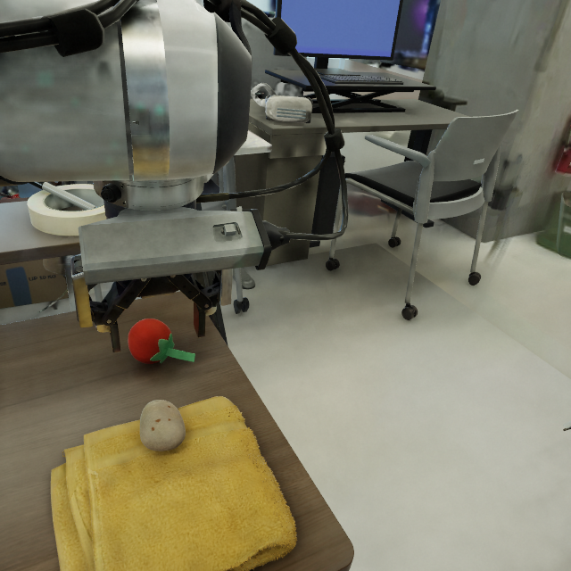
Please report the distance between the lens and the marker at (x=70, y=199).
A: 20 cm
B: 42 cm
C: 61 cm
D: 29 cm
C
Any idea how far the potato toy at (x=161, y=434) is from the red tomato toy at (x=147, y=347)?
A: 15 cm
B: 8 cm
A
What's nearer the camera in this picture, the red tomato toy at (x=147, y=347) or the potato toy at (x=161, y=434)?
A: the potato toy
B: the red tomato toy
A
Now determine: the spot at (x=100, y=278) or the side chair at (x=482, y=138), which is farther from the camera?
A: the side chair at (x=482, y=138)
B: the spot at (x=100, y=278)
A
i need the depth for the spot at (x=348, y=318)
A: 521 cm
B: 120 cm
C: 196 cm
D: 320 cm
C
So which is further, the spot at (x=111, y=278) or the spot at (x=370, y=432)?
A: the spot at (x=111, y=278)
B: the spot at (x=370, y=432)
B
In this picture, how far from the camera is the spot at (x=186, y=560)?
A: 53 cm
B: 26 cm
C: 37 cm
C
